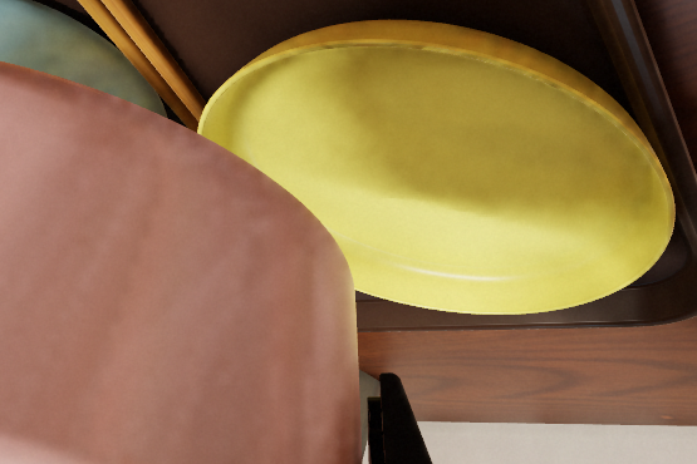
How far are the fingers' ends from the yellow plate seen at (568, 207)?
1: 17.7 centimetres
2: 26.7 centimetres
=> 1
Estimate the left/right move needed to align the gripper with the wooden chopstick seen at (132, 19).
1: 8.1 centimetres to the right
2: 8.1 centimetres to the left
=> 2
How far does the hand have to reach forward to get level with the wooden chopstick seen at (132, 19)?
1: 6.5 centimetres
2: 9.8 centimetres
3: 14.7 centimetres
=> 3
